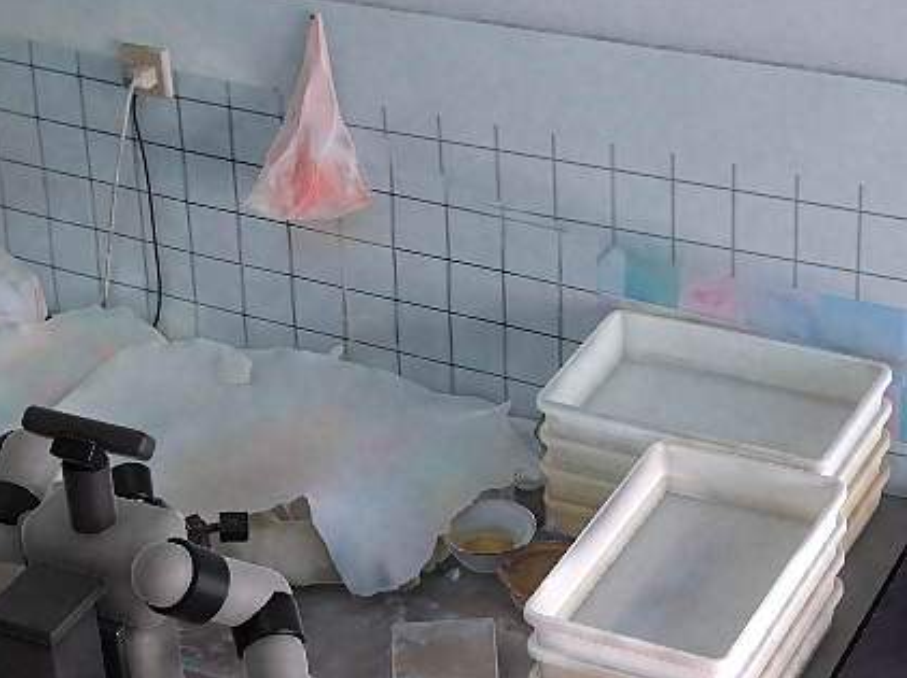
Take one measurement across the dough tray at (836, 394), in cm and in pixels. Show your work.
True size ≈ 47.3 cm
Edge pixels: (562, 366), (863, 428)
Apparent size = sqrt((863 - 562)^2 + (428 - 366)^2) = 307 px
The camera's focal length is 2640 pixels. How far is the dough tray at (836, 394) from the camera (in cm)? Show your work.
Depth = focal length * true size / apparent size = 2640 * 47.3 / 307 = 406.7 cm
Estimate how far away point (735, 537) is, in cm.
374.8
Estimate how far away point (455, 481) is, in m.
4.070
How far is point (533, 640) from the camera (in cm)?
354.8
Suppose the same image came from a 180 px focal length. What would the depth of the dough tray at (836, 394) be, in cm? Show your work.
Depth = focal length * true size / apparent size = 180 * 47.3 / 307 = 27.7 cm
